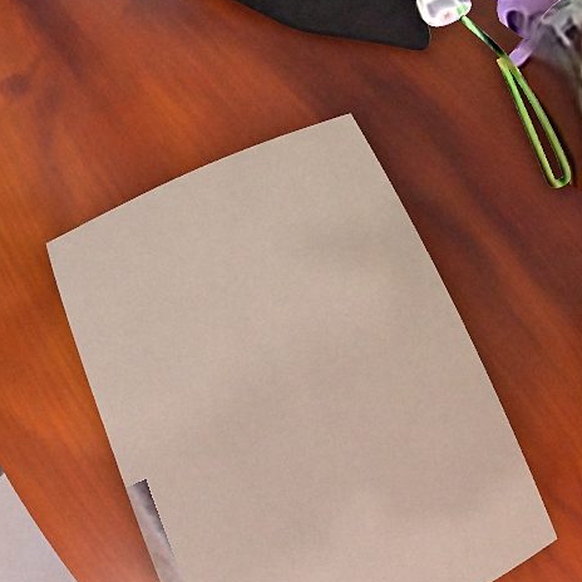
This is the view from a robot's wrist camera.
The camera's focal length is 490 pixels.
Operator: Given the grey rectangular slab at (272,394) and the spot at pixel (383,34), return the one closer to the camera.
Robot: grey rectangular slab at (272,394)
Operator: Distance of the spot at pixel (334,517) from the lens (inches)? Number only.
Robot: 7.4
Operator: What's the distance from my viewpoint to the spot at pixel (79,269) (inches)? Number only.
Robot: 8.5
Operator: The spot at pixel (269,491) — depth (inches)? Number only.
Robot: 7.5
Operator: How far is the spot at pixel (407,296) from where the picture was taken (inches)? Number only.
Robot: 8.5
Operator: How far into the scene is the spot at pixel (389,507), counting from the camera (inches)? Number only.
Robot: 7.5
